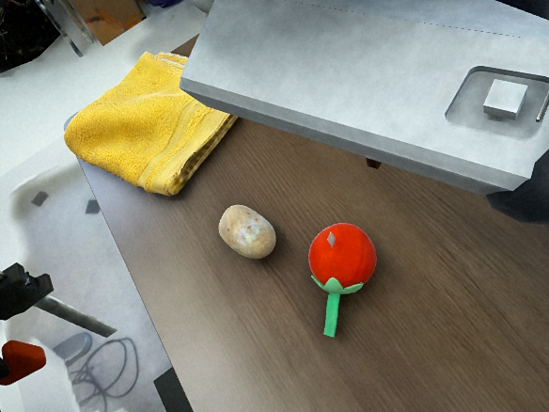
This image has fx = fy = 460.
Question: Depth check: which is nearer the camera, the toy potato at <243, 220> or the spot at pixel <76, 289>? Reply in plain English.
Answer: Should be the toy potato at <243, 220>.

Question: Depth check: which is nearer the camera, the red tomato toy at <352, 248> or the yellow towel at <135, 150>? Reply in plain English.
Answer: Should be the red tomato toy.

Question: Depth check: which is nearer the camera, the spot at pixel <272, 22> or the spot at pixel <70, 90>? Reply in plain English.
Answer: Should be the spot at pixel <272, 22>.

Question: Depth check: which is nearer the camera, the spot at pixel <428, 325> or the spot at pixel <61, 74>? Reply in plain English.
Answer: Should be the spot at pixel <428, 325>.

Question: Depth check: which is nearer the camera, the spot at pixel <368, 245> or the spot at pixel <126, 229>? Reply in plain English.
Answer: Should be the spot at pixel <368, 245>.

